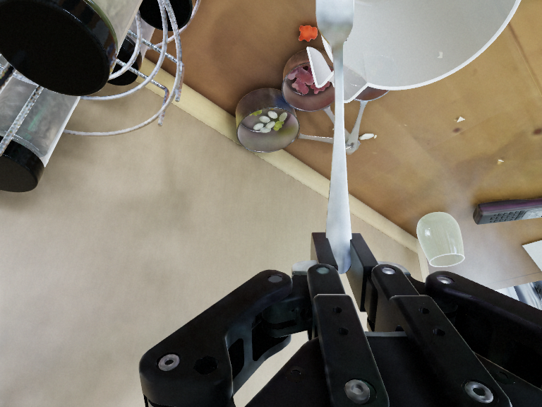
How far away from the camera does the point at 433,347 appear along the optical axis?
0.081 m

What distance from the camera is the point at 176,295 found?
315 millimetres

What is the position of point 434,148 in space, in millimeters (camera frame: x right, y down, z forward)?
(258, -86, 519)

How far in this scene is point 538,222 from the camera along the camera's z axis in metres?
0.704

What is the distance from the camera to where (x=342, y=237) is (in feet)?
0.519

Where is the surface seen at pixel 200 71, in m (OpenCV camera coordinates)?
(-0.088, -0.164, 0.408)

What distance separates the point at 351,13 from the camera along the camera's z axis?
0.573ft

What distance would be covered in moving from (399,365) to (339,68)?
0.437ft

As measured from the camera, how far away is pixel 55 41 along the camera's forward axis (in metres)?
0.133

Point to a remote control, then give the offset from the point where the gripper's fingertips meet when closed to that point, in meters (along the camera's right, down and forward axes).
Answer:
(487, 214), offset (0.375, -0.004, 0.450)

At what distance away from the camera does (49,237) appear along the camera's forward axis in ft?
0.850

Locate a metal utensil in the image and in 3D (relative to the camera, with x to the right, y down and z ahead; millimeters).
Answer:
[338,220], at (33, 8, 159)

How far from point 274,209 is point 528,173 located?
45.8 cm

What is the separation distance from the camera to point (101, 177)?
0.305 meters

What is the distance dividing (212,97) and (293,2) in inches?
6.25

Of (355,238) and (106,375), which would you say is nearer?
(355,238)

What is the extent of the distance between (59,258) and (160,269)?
84 millimetres

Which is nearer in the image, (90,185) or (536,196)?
(90,185)

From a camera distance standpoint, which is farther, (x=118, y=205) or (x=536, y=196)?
(x=536, y=196)

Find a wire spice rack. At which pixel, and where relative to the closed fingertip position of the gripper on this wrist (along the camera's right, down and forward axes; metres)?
(178, 80), offset (-0.095, -0.107, 0.050)

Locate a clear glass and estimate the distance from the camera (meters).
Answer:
(438,227), 0.634 meters
